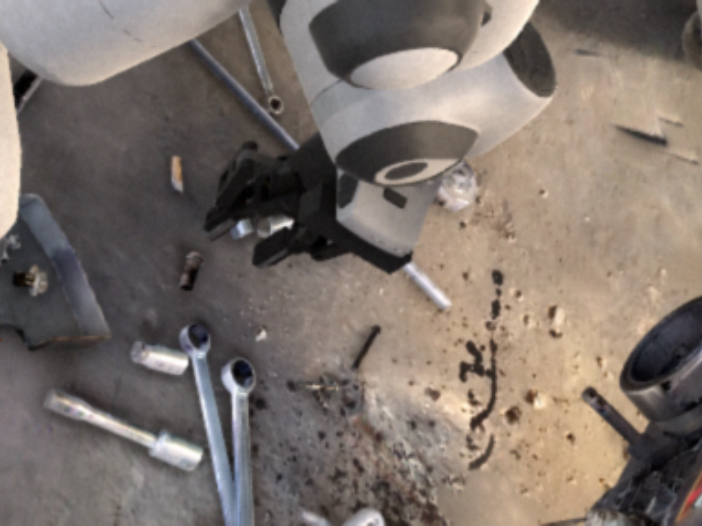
The photo places the bolt located at (187, 276) at a depth of 2.97 metres.
The photo places the round black motorcycle component located at (677, 351) at a depth of 2.88 metres.
The photo places the large silver combination wrench located at (242, 408) at a depth of 2.96 metres.
The photo places point (21, 318) at a depth of 2.85 metres.
The photo places point (70, 165) at a depth of 2.95 metres.
The photo places point (446, 504) at a depth of 3.08 metres.
The offset in depth of point (436, 514) relative to point (95, 59) is 0.75 metres.
